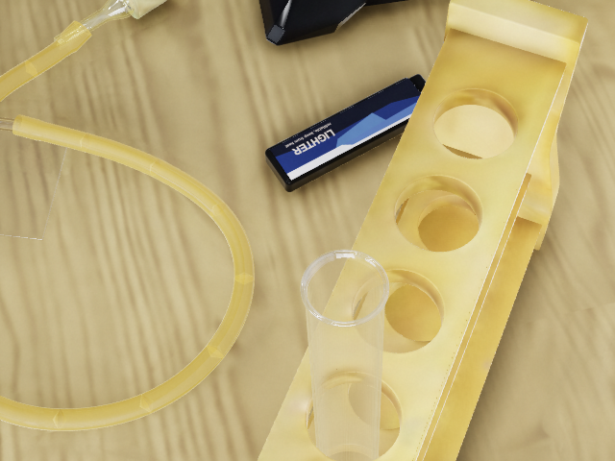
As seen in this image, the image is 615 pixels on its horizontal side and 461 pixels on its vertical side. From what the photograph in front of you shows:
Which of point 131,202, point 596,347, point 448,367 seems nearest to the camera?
point 448,367

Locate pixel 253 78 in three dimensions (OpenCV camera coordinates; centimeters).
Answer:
(-2.6, -7.3, 53.5)

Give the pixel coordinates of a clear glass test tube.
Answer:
[355, 291]

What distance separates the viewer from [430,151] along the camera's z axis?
14.35 inches

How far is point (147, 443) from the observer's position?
17.92 inches

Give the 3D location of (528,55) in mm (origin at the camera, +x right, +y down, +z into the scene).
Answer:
(75, -60, 380)

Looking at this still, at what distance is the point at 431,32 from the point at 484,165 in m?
0.202

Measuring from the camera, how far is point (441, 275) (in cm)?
34.4

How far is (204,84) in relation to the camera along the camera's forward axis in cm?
53.4

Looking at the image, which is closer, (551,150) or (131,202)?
(551,150)

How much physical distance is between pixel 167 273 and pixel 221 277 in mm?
24

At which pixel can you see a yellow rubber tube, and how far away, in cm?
(68, 415), 45.1 cm

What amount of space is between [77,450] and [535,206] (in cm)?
21.3

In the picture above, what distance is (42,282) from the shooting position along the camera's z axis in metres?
0.487

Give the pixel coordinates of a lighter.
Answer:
[328, 136]

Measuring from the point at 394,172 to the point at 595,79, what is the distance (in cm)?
21.3

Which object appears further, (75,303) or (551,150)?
(75,303)

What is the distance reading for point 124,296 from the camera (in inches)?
19.07

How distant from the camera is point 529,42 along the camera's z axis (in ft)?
1.237

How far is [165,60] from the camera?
54.0cm
